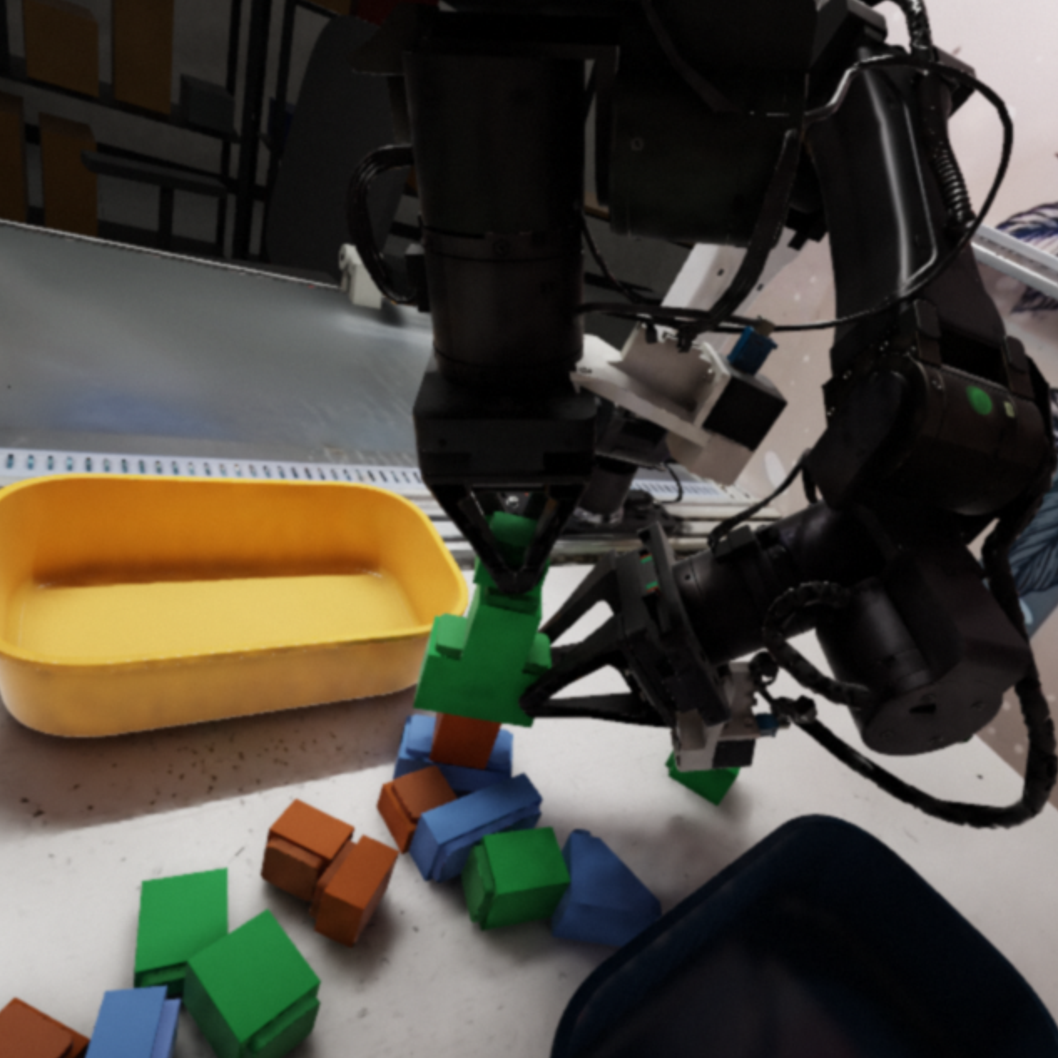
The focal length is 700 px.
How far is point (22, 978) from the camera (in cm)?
26.8
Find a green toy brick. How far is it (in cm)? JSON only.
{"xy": [233, 995], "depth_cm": 26.0}
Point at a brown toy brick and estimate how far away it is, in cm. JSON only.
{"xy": [406, 809], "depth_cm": 35.7}
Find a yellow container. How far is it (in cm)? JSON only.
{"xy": [67, 574], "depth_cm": 42.7}
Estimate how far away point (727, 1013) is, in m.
0.350
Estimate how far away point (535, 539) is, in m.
0.303
